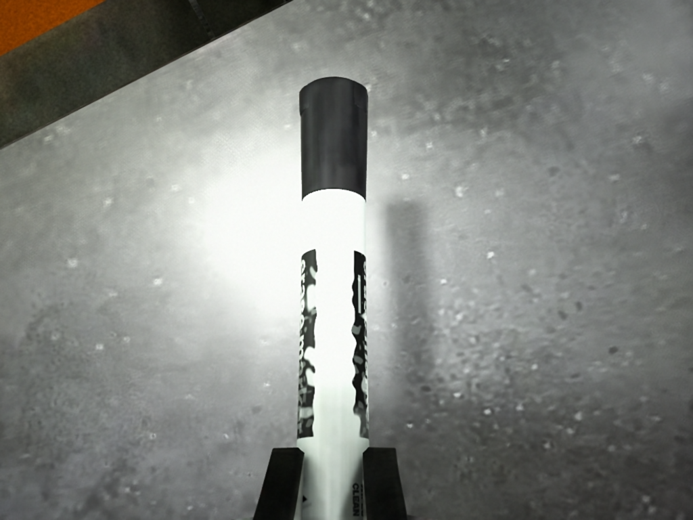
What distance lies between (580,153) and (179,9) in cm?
122.1

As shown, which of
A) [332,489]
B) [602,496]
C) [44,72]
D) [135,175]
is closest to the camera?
[332,489]

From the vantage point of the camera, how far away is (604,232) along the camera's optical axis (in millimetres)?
270

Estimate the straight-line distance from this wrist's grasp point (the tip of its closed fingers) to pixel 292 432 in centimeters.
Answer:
12.7

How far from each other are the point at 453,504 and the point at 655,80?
0.19 meters

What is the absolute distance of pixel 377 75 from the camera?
0.28m

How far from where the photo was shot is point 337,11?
286 mm

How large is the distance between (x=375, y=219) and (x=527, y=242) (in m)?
0.06

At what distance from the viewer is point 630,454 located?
0.860 feet

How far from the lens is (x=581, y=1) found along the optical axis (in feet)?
0.92

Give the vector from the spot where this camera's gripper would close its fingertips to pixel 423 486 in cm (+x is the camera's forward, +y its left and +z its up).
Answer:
(11.9, -3.4, -4.0)

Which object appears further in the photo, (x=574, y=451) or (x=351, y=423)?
(x=574, y=451)

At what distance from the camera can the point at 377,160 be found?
0.28 m

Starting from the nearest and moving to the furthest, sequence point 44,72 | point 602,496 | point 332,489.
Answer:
point 332,489 → point 602,496 → point 44,72

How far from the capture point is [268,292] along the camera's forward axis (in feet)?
0.91

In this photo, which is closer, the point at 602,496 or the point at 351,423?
the point at 351,423

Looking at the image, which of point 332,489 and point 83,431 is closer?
point 332,489

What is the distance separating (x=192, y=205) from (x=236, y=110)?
0.147ft

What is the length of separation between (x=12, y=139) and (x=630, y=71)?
1318mm

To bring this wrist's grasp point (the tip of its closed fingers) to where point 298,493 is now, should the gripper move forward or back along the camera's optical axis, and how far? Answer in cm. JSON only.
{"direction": "back", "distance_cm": 2.3}

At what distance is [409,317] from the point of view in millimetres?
273

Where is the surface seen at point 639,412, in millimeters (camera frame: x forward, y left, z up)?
(263, -115, -60)

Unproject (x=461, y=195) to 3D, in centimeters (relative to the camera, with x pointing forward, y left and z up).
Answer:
(27.6, -4.7, 2.7)

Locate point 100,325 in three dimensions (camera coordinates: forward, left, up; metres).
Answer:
(0.282, 0.104, -0.028)

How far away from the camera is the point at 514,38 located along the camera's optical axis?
28.0cm

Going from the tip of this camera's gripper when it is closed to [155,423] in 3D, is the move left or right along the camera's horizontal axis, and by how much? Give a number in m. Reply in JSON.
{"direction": "left", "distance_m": 0.076}

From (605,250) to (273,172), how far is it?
14.0cm
